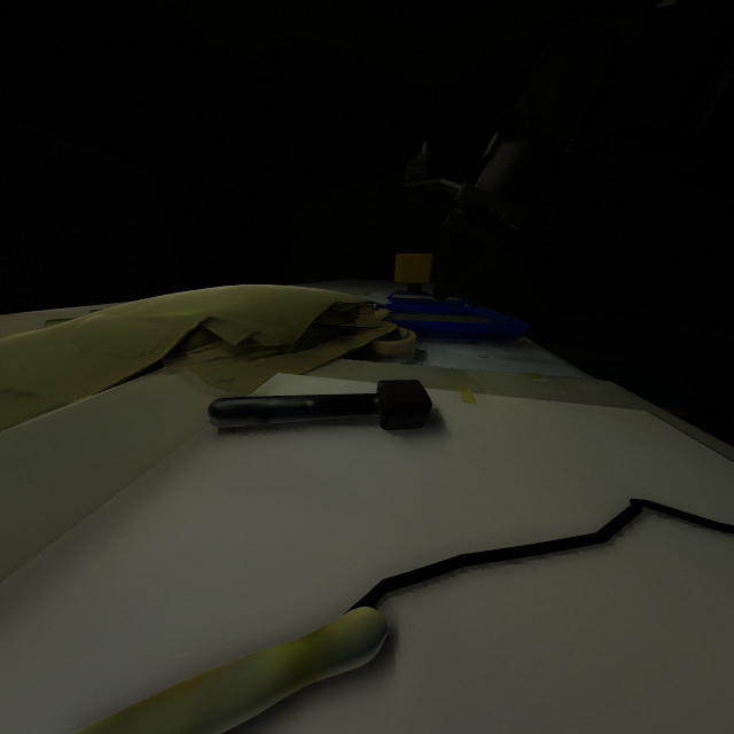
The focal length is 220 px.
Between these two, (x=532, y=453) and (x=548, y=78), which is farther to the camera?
(x=548, y=78)

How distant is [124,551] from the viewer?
0.225ft

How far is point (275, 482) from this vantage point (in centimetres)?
9.2

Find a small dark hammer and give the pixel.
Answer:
[405,405]

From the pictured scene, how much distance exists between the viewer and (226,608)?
58 mm

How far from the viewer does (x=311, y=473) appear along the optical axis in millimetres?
97

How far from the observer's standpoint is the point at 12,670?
0.048 m

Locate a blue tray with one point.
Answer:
(507,321)

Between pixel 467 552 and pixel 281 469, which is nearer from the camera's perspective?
pixel 467 552

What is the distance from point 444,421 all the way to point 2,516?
18.5 cm

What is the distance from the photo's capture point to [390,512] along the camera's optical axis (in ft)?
0.268

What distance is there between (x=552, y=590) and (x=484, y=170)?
304mm

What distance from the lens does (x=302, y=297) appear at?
0.950 feet

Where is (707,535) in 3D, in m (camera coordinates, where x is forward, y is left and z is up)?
(0.077, -0.119, -0.059)

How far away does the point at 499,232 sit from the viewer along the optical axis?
0.685ft

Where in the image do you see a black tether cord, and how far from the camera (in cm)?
(585, 540), 7.2 cm

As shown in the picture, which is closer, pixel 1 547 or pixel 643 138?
pixel 1 547

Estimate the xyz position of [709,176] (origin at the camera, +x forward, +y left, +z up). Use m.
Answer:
(0.198, -0.307, 0.171)

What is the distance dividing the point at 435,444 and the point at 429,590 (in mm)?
60

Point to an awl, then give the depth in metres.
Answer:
[258, 684], 0.043 metres

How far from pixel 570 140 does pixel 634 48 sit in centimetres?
5.1
